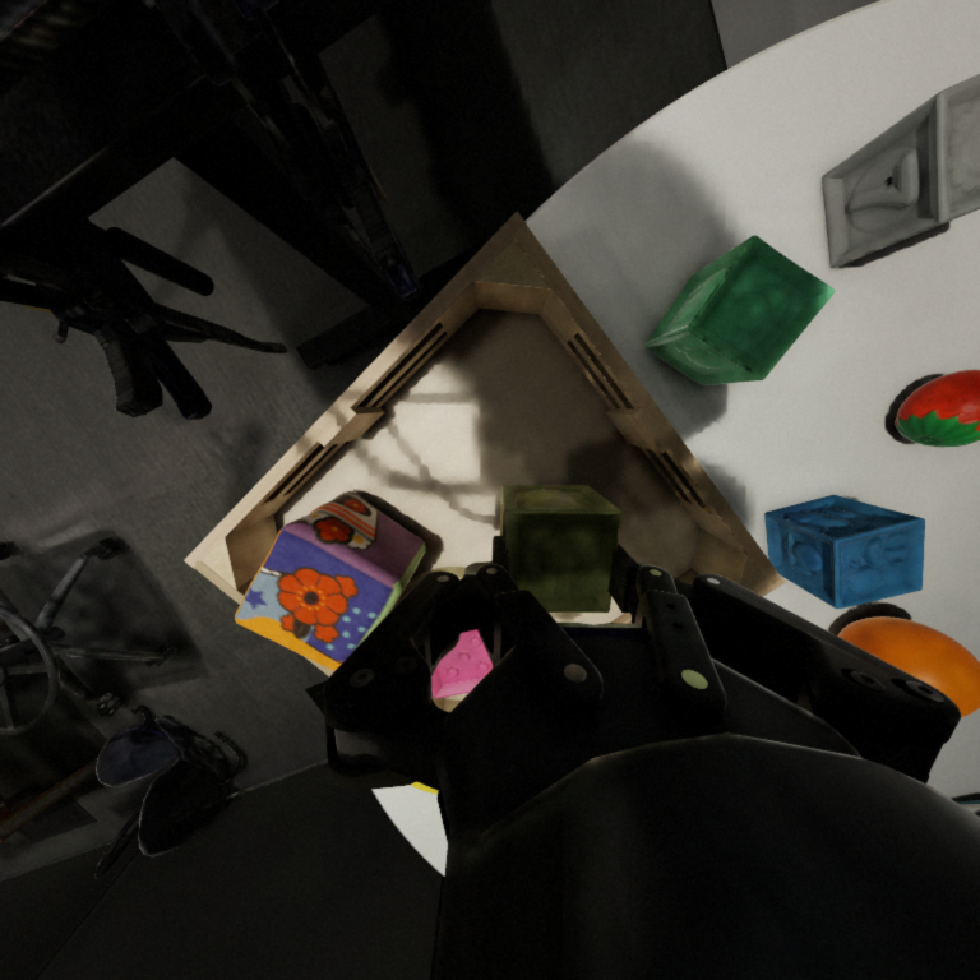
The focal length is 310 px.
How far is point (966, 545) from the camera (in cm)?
25.1
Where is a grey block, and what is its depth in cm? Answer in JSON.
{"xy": [941, 171], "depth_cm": 14.6}
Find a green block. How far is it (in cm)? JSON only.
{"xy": [576, 522], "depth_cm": 14.3}
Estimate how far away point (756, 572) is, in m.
0.20
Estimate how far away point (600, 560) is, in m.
0.15
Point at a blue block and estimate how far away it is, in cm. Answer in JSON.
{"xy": [873, 549], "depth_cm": 19.7}
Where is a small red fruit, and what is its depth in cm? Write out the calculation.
Pixel: (938, 410)
Edges: (937, 377), (937, 446)
Apparent size = 446 - 377 = 69 px
Actual size ≈ 4.5 cm
Distance from the camera = focal length × actual size / apparent size = 310 × 4.5 / 69 = 20.2 cm
